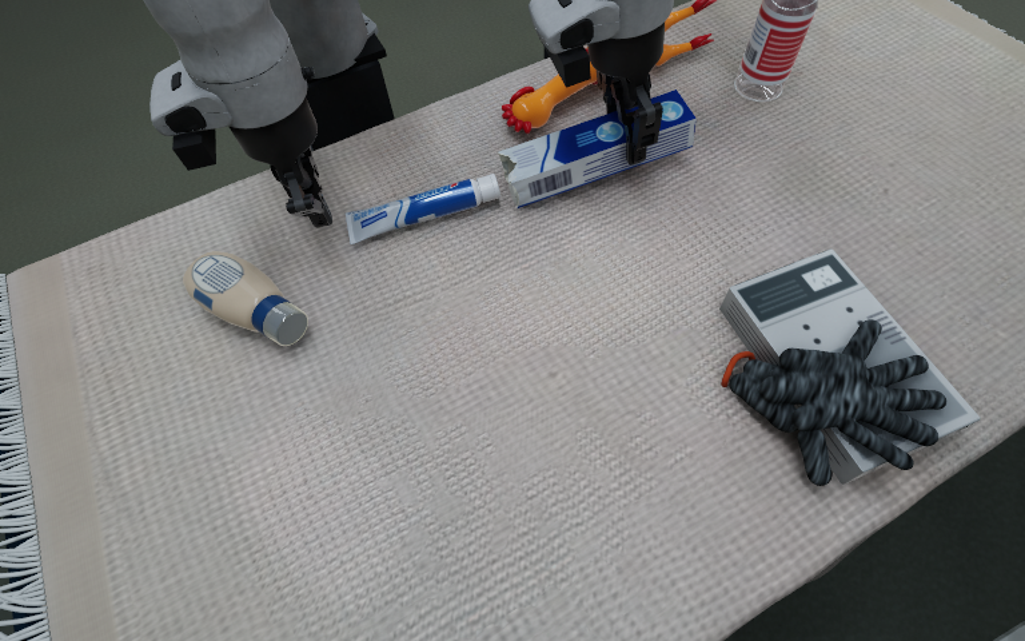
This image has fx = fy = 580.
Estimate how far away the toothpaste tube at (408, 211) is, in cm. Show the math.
Actual size ~ 16.2 cm
Edge pixels: (348, 228), (480, 192)
Size in the image = sqrt((480 - 348)**2 + (228 - 192)**2) = 137 px
Depth = focal length * actual size / size in the image = 580 * 16.2 / 137 = 68.6 cm
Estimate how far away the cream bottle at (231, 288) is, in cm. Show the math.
Actual size ~ 6.7 cm
Edge pixels: (212, 313), (252, 263)
Size in the image = sqrt((252 - 212)**2 + (313 - 263)**2) = 64 px
Depth = focal length * actual size / size in the image = 580 * 6.7 / 64 = 60.7 cm
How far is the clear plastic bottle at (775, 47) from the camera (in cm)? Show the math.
Actual size ~ 6.2 cm
Edge pixels: (750, 38), (797, 55)
Size in the image = sqrt((797 - 750)**2 + (55 - 38)**2) = 50 px
Depth = focal length * actual size / size in the image = 580 * 6.2 / 50 = 71.9 cm
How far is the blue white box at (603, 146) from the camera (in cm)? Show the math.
Actual size ~ 22.5 cm
Edge pixels: (507, 180), (693, 115)
Size in the image = sqrt((693 - 507)**2 + (180 - 115)**2) = 197 px
Depth = focal length * actual size / size in the image = 580 * 22.5 / 197 = 66.2 cm
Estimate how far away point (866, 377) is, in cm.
50.3
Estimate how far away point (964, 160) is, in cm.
71.2
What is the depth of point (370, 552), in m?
0.51
